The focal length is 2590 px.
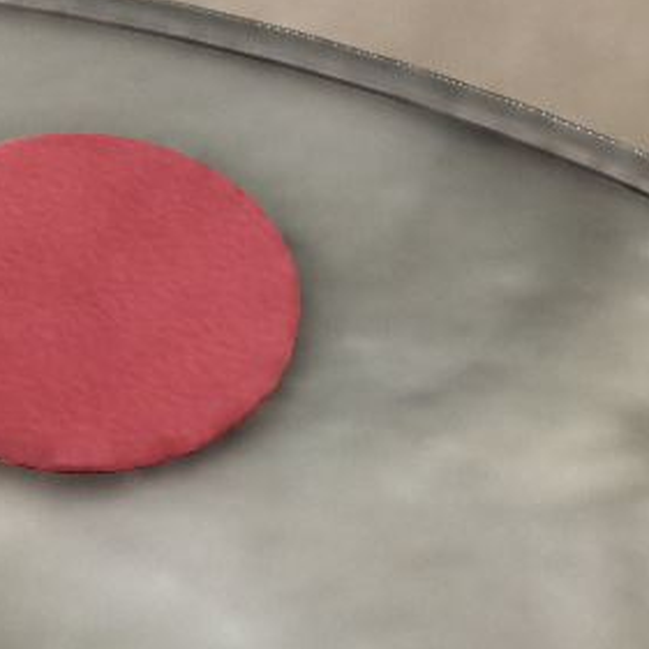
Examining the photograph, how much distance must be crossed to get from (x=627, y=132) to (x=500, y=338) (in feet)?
3.673

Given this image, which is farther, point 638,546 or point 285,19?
point 285,19

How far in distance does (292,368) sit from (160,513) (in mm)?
47

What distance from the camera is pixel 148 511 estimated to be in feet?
1.630

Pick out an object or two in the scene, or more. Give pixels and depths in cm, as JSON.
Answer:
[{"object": "red round coaster", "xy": [84, 264], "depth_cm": 52.7}]

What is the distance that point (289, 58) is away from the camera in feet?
1.917

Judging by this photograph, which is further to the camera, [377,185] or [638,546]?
[377,185]

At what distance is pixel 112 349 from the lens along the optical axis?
0.513 m

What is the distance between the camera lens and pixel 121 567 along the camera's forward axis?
487 millimetres

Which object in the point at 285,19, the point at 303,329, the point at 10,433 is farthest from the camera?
the point at 285,19

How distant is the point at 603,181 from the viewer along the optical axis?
0.572 m

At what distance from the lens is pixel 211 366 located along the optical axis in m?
0.514

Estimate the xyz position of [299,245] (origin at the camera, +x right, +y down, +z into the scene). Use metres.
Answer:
(-0.005, -0.017, 0.548)

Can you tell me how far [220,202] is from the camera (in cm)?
54.4

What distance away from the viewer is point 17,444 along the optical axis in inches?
19.48

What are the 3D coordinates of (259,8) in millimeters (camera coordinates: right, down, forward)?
(-42, -204, 1675)

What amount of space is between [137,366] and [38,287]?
0.092 feet

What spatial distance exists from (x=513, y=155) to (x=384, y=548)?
0.114 meters
